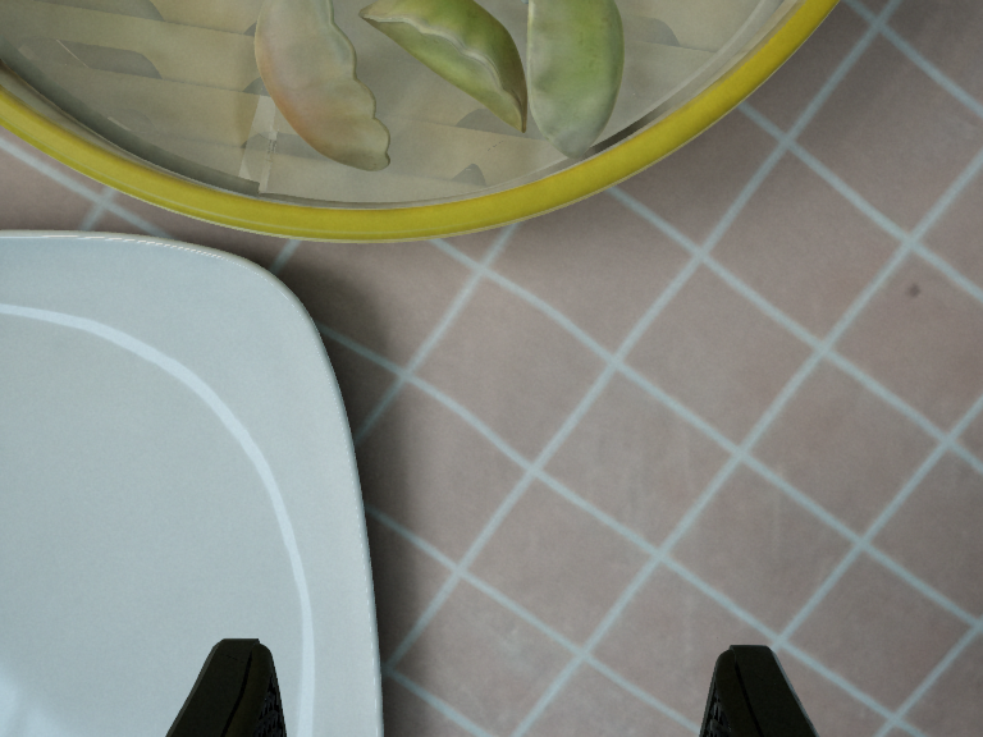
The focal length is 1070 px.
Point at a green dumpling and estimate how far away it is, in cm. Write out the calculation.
Location: (442, 24)
Opposite edges: (439, 75), (486, 10)
Size in the image = sqrt((486 - 439)^2 + (75 - 10)^2) = 80 px
Physical size ≈ 1.8 cm
Depth = focal length * physical size / size in the image = 1070 * 1.8 / 80 = 24.1 cm
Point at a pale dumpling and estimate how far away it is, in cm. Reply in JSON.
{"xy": [286, 54], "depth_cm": 23.7}
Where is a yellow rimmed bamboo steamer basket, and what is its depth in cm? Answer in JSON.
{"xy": [649, 150], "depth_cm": 22.6}
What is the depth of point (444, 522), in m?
0.317
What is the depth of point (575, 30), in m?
0.235
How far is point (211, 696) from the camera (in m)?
0.110
